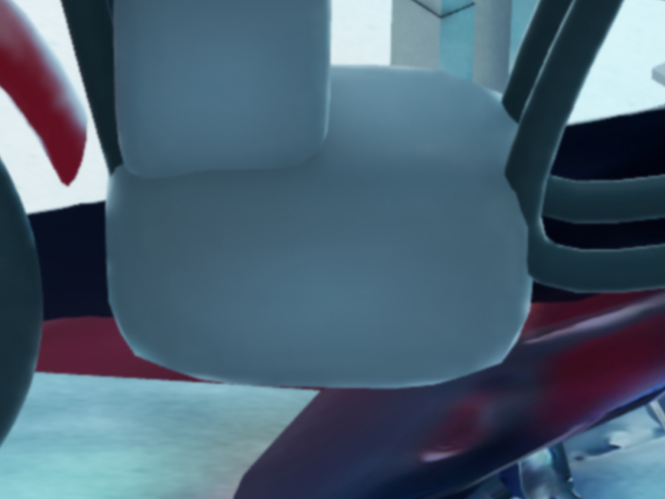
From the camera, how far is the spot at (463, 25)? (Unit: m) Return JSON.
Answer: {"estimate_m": 3.77}
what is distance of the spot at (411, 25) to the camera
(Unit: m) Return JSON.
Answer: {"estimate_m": 3.78}
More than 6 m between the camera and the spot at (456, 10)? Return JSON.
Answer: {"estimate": false}
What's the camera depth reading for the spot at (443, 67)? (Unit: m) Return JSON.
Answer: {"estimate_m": 3.78}
